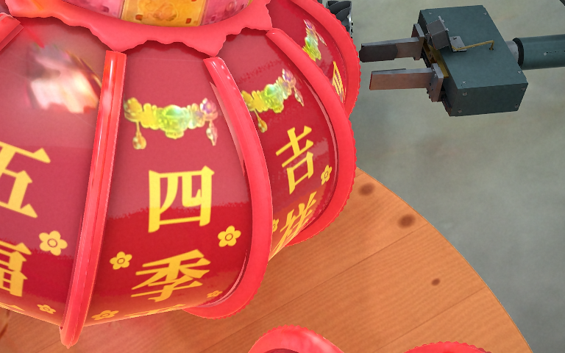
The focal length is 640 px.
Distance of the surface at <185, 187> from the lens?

I'd say 52.2 centimeters.

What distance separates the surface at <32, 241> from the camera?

49.4 centimeters from the camera.

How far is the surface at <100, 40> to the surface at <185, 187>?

About 13.5 centimeters.

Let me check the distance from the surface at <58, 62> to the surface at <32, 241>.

Roughly 13.9 centimeters in a straight line.

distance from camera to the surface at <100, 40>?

About 51.3 centimeters.

